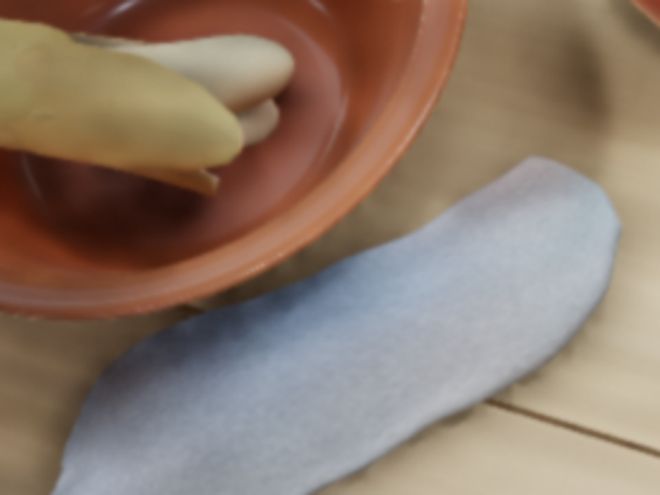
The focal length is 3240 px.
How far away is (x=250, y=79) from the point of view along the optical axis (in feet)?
2.611

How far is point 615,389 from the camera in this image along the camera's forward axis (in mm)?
747

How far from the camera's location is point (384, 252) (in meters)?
0.768

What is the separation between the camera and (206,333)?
30.63 inches

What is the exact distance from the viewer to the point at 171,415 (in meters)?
0.757

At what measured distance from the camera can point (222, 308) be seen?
781mm

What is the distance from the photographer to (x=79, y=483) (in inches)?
29.66

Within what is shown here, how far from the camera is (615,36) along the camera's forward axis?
0.800 meters

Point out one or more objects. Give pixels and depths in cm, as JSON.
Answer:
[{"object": "banana", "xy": [232, 85], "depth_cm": 79.4}]
